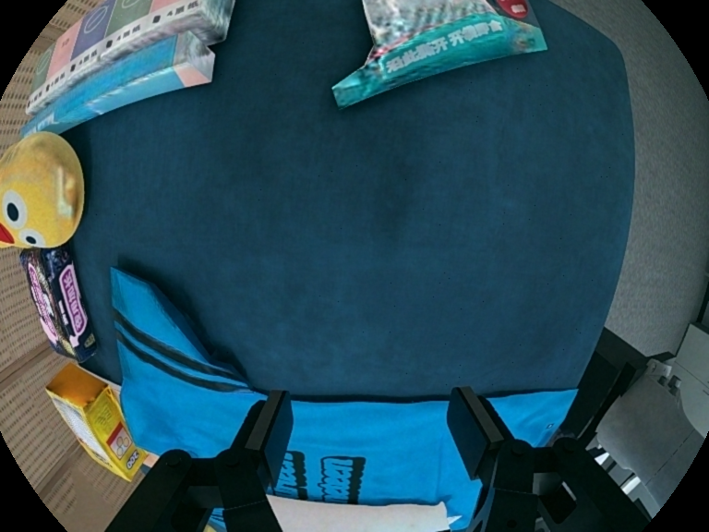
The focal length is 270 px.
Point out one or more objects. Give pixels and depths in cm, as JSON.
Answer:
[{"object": "yellow plush toy", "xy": [56, 199], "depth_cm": 12.1}, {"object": "black package", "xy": [66, 318], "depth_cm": 17.3}, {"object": "yellow package", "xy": [96, 397], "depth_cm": 19.8}, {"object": "blue flat package", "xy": [130, 72], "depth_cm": 10.8}]

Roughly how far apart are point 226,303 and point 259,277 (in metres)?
0.039

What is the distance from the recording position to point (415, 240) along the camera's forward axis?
0.185m

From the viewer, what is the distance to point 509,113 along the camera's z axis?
0.157 meters

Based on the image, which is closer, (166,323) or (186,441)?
(166,323)

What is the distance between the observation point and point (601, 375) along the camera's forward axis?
0.880 feet

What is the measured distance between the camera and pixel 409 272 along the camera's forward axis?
0.629ft

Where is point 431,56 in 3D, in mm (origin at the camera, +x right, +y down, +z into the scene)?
(50, -135, 133)

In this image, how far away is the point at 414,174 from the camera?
17.3 cm

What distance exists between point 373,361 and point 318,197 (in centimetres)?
13.7

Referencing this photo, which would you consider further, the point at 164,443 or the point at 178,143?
the point at 164,443

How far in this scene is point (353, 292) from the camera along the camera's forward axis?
0.196m

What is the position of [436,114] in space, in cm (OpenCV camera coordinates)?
(5.7, -10.4, 16.1)

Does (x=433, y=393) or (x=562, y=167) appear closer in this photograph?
(x=562, y=167)

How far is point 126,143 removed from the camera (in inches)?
6.32

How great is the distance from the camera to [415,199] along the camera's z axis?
6.98 inches

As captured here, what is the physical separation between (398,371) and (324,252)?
11.9 cm

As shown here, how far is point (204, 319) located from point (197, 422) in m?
0.148
